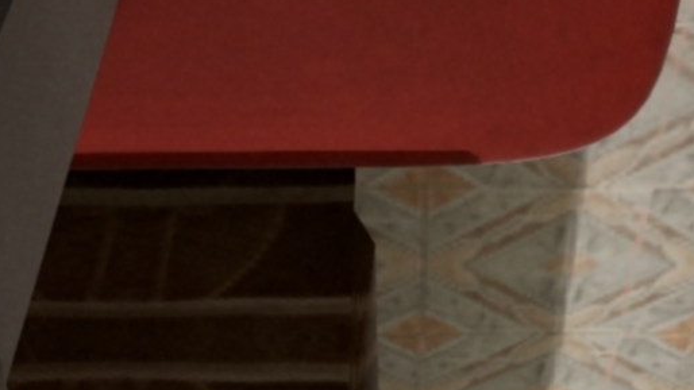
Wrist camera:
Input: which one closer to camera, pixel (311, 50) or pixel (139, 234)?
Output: Pixel (311, 50), I think.
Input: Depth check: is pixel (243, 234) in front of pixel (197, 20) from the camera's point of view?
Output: No.
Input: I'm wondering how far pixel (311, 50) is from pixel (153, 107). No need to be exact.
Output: roughly 6 inches
